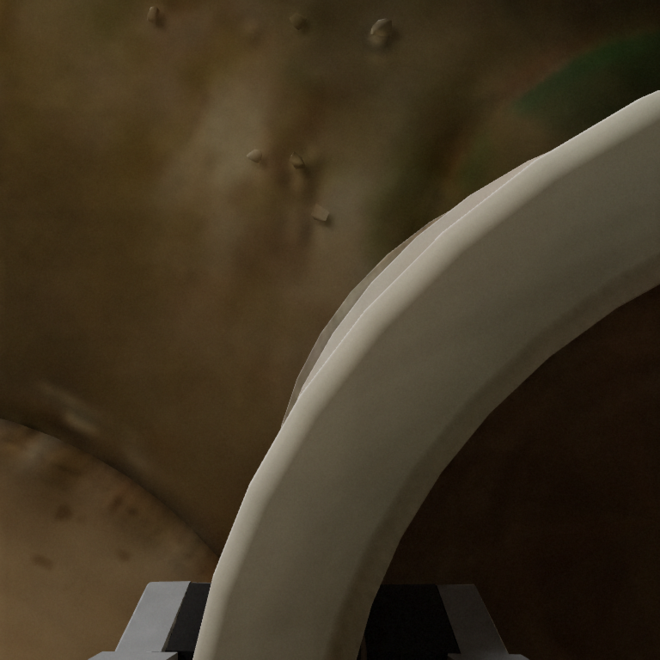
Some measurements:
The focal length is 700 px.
In the real scene, the spot at <550, 504> and the spot at <579, 479> are separated by 0.7 cm, point to point.
The spot at <192, 575> sits 19.4 cm from the camera.
The real-world distance between the spot at <518, 402> and the spot at <479, 455> is approximately 1.1 cm.
For the spot at <479, 455> versus the spot at <55, 546>, closer to the camera is the spot at <479, 455>.
The camera's distance to the spot at <550, 504> comes out to 12.3 cm.
Relative to the camera, the spot at <579, 479> sits at a depth of 12.2 cm.
In the real scene, the spot at <192, 575> and the spot at <538, 499> are separated by 11.0 cm, point to point.
The camera's distance to the spot at <518, 402> comes out to 11.7 cm.
